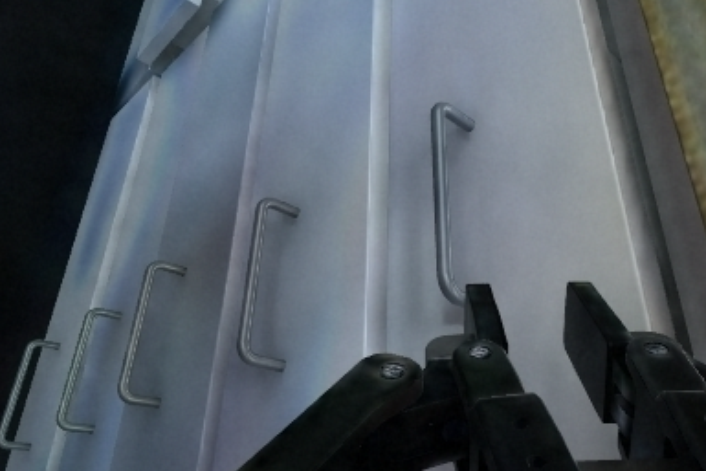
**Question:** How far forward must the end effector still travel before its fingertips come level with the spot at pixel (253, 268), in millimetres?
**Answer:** about 166 millimetres

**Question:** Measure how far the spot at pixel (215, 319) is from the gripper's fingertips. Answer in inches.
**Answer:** about 11.5 inches

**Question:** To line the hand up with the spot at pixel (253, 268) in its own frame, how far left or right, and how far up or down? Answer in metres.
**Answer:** left by 0.127 metres, down by 0.051 metres

